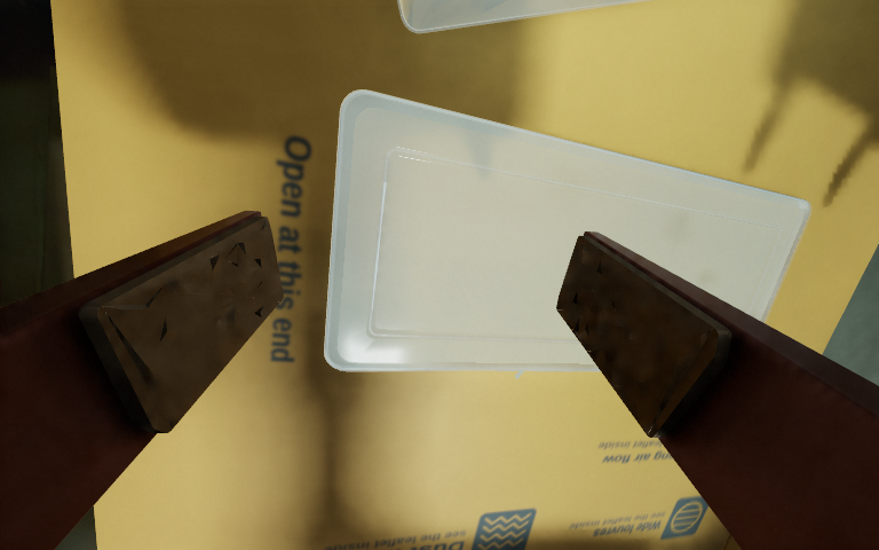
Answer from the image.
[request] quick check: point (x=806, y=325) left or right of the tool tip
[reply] Right.
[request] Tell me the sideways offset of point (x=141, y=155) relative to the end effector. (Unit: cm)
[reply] Left by 10.4 cm.
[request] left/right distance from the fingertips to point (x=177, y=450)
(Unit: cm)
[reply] Left by 11.9 cm.
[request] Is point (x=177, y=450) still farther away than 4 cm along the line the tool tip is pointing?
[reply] No.
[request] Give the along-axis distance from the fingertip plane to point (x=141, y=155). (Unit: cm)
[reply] 5.0 cm.
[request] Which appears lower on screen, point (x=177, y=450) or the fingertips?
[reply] Point (x=177, y=450).
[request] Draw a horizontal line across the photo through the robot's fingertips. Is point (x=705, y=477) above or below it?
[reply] Below.
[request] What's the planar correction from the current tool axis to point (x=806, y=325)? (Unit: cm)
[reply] Right by 29.4 cm, down by 10.5 cm.
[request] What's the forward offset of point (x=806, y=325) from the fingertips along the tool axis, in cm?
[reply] 10.1 cm.
